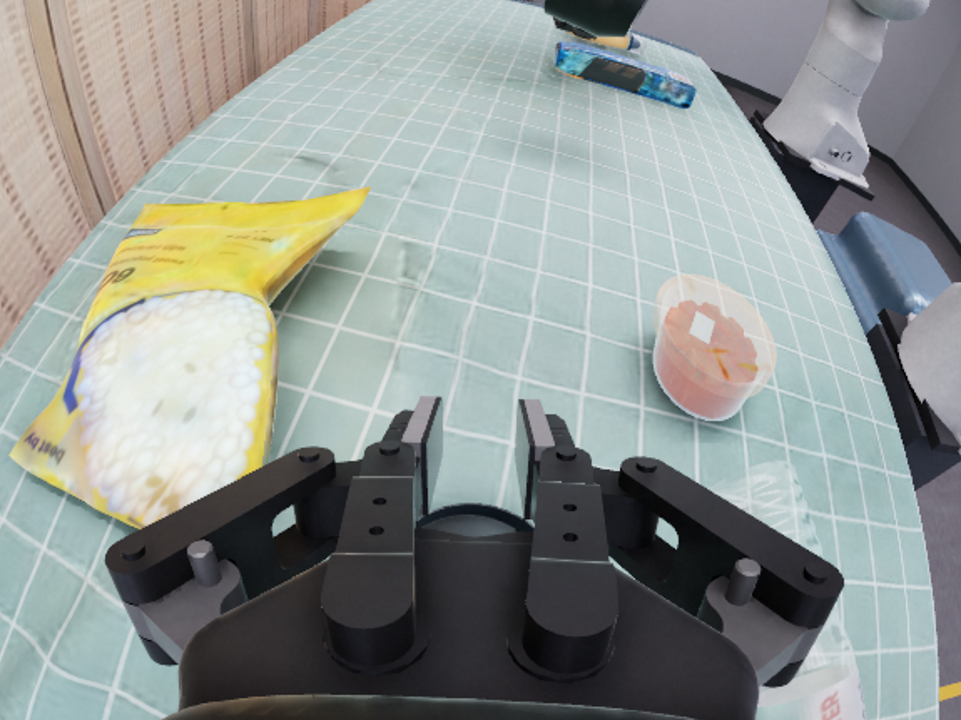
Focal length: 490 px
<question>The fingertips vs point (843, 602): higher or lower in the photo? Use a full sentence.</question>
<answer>In the photo, the fingertips appear higher than point (843, 602).</answer>
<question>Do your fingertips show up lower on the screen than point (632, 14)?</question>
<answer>Yes.</answer>
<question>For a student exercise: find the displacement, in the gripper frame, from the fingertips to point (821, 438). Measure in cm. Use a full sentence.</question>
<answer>The end effector reaches point (821, 438) with its fingertips after moving 25 cm right, 7 cm down and 14 cm forward.</answer>
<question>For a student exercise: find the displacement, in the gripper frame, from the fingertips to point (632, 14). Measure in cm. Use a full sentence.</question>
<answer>The end effector reaches point (632, 14) with its fingertips after moving 12 cm right, 24 cm up and 23 cm forward.</answer>
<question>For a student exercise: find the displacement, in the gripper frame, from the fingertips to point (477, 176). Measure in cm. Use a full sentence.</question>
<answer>The end effector reaches point (477, 176) with its fingertips after moving 1 cm left, 10 cm up and 30 cm forward.</answer>
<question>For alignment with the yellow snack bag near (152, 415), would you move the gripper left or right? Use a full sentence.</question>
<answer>The lateral correction needed for the yellow snack bag near (152, 415) is to the left.</answer>
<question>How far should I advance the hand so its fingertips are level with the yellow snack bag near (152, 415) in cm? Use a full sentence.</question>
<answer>Projected onto the approach axis, the distance from the fingertips to the yellow snack bag near (152, 415) comes to 3 cm.</answer>
